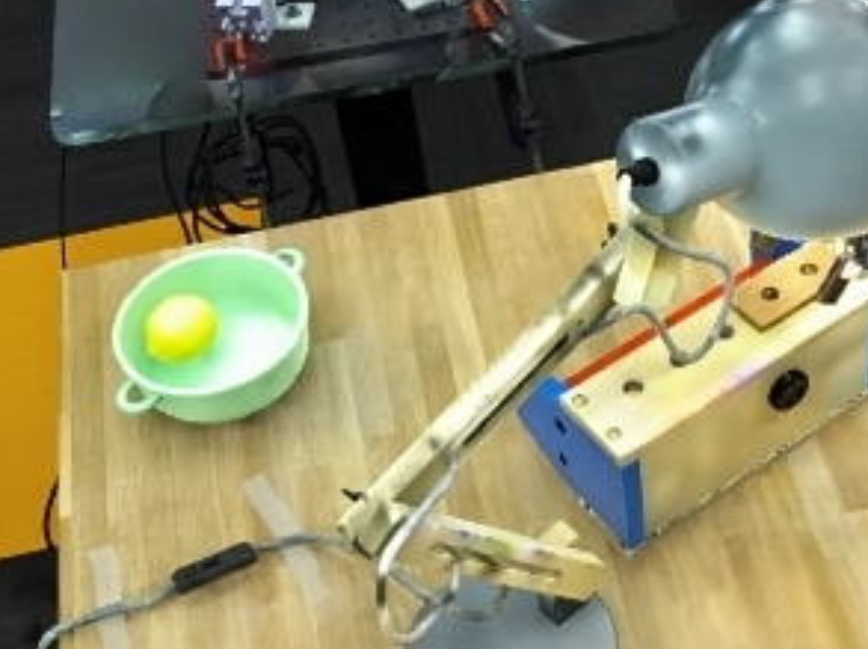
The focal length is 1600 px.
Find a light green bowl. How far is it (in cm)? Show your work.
Pixel: (238, 360)
Opposite edges: (113, 334), (308, 334)
Size in the image = 308 - 113 = 195 px
Actual size: about 15.7 cm
Distance = focal length * actual size / size in the image = 1600 * 15.7 / 195 = 128.8 cm
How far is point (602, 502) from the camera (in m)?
1.137
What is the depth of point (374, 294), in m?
1.348
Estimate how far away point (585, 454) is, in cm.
111.8
